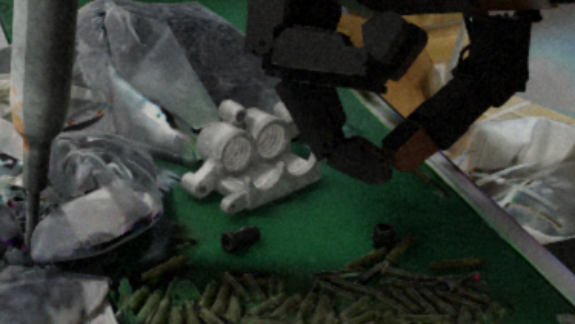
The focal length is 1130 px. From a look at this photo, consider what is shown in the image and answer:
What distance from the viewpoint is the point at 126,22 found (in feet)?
2.770

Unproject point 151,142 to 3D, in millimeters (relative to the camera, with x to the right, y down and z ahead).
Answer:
(-96, -14, 806)

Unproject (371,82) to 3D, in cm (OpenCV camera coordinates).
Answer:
(4.5, -4.3, 60.3)

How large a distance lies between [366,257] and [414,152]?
69 mm

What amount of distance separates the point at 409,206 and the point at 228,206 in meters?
0.121

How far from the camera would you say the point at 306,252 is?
2.274ft

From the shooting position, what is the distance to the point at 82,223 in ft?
2.127

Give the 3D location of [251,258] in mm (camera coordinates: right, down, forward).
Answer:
(-22, 59, 688)

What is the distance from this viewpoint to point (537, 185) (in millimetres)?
1553

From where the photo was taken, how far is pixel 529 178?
1.606 metres

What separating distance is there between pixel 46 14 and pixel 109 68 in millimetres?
241

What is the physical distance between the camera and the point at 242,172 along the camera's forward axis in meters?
0.761

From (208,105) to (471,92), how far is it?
191 millimetres

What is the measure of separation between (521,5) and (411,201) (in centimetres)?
16.5

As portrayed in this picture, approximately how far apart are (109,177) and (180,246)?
0.061 metres

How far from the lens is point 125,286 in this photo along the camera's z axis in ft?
2.114

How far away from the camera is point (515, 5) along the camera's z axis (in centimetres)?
64.4

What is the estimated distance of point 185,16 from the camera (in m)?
0.926
